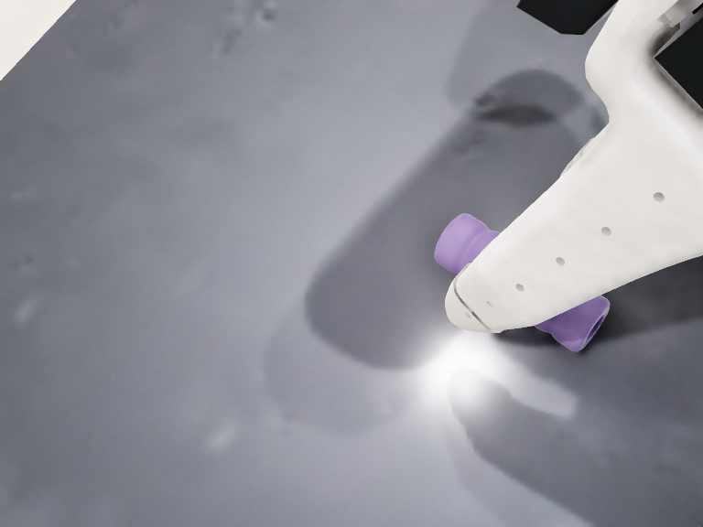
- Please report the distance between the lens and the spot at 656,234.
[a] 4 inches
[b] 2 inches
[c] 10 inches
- a
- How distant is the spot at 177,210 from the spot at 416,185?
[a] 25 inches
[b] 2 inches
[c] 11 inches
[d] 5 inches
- b
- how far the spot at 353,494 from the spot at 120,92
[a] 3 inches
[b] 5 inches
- b
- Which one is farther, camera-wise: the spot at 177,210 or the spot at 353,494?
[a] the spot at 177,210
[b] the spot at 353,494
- a
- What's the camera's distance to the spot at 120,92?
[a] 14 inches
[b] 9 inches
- b
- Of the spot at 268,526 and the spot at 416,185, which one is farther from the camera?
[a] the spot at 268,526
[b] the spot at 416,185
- b
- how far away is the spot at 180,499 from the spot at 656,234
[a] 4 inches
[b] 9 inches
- a
